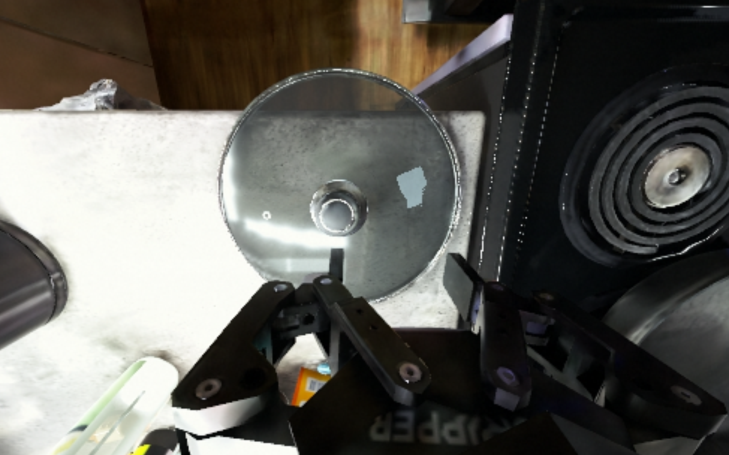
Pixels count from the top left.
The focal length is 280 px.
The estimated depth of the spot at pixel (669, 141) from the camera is 24.6 centimeters.
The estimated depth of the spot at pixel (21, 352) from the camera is 36.8 centimeters.
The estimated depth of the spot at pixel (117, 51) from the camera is 77.8 centimeters.
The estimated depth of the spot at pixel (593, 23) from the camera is 22.7 centimeters.
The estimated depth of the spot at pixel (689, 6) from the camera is 21.9 centimeters.
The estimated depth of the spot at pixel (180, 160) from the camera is 29.7 centimeters.
